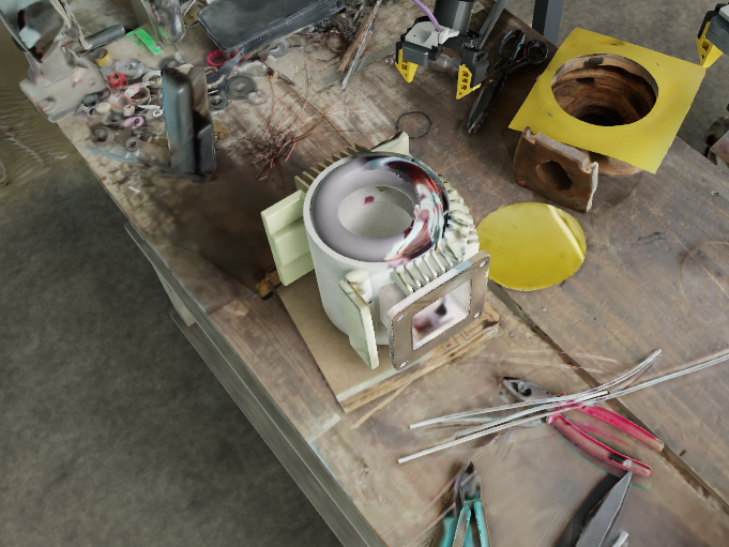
Comparing the black case at column 237, row 33 and the finned green motor stator at column 427, row 256, the smaller distance from the camera belongs to the finned green motor stator.
Comparing pixel column 716, row 160 and the dark upright block at column 176, row 82, the smaller distance from the camera belongs to the dark upright block at column 176, row 82.
Comparing the green handled pliers at column 473, row 501 and the yellow sheet at column 651, row 142, the smaller distance from the camera belongs to the green handled pliers.
Comparing pixel column 88, row 298 and pixel column 383, row 508, the smaller distance from the camera belongs to pixel column 383, row 508.
Comparing pixel column 659, row 34 and pixel column 505, row 546, the smaller distance from the camera belongs to pixel column 505, row 546.
Comparing pixel column 130, row 173 and pixel column 461, row 546, the smaller distance from the camera belongs to pixel column 461, row 546.
